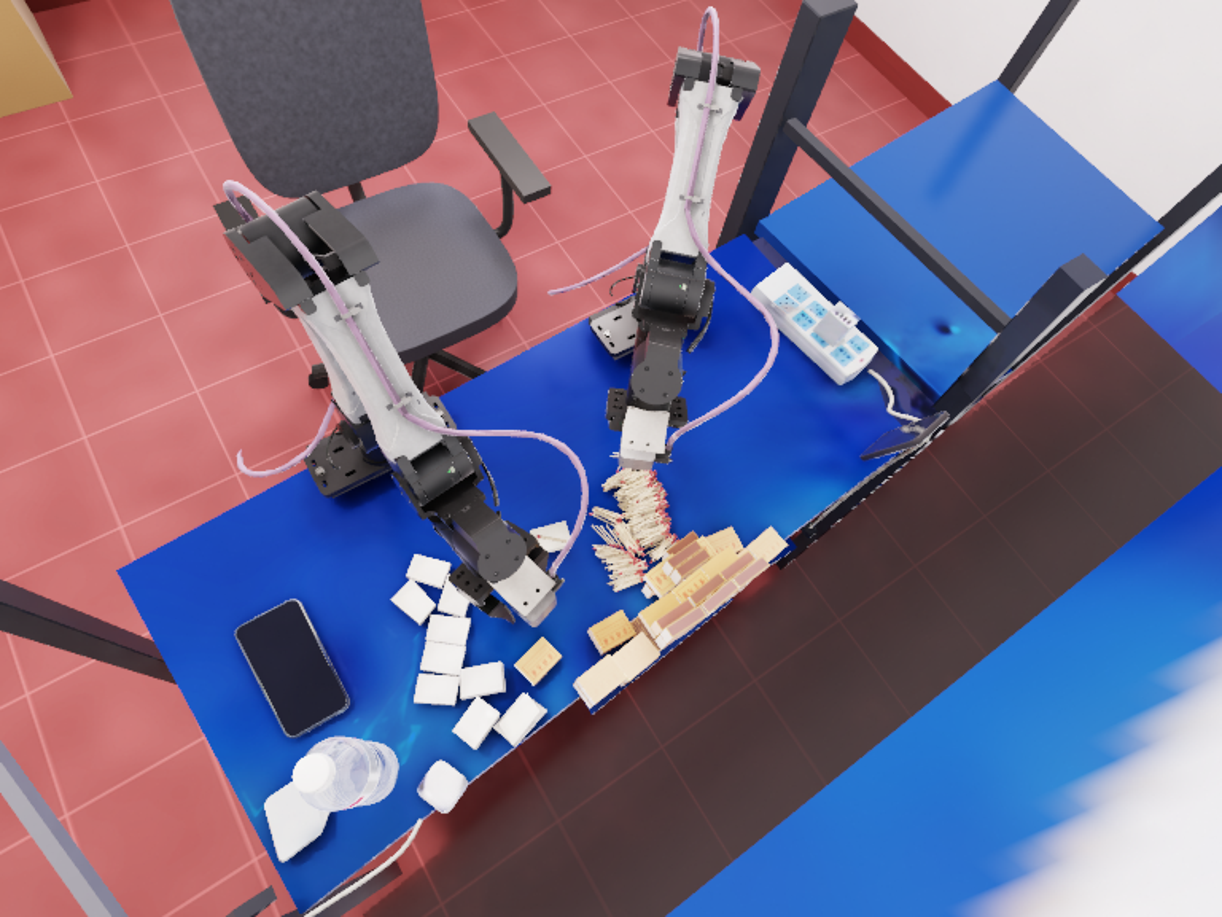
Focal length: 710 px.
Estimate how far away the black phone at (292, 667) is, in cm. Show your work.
Physical size: about 15.9 cm
Edge pixels: (264, 612), (321, 724)
Apparent size = sqrt((321 - 264)^2 + (724 - 612)^2) = 126 px
Depth = focal length * physical size / apparent size = 710 * 15.9 / 126 = 89.6 cm
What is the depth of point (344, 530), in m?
0.958
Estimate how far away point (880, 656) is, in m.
1.910
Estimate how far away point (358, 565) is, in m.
0.940
